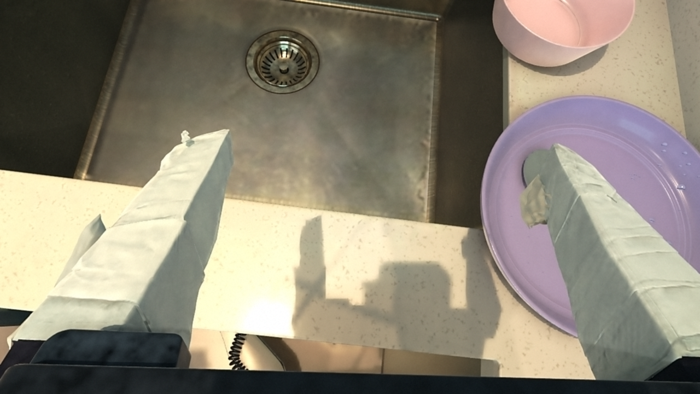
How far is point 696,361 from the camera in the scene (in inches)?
2.70

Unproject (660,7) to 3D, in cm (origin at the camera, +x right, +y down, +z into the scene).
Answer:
(31.4, -19.1, 39.7)

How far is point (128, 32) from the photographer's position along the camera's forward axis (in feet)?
1.930

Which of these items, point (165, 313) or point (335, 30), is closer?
point (165, 313)

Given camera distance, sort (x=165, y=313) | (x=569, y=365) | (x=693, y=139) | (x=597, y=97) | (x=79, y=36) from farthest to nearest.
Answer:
(x=79, y=36) → (x=693, y=139) → (x=597, y=97) → (x=569, y=365) → (x=165, y=313)

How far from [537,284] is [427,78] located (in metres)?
0.385

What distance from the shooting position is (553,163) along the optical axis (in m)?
0.125

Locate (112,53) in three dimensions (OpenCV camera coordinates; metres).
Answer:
(-0.342, -0.207, 0.567)

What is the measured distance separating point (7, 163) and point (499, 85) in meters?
0.514

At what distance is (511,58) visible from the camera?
1.211 ft

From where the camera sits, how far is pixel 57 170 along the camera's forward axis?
48.5cm

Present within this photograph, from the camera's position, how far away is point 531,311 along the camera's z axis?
30.6 cm

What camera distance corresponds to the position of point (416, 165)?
55.9 centimetres

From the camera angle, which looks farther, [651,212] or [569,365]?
[651,212]

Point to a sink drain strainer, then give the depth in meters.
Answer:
(280, 70), 0.612 meters

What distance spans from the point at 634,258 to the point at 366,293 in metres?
0.228

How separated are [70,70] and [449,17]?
0.519 m

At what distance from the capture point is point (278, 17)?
613mm
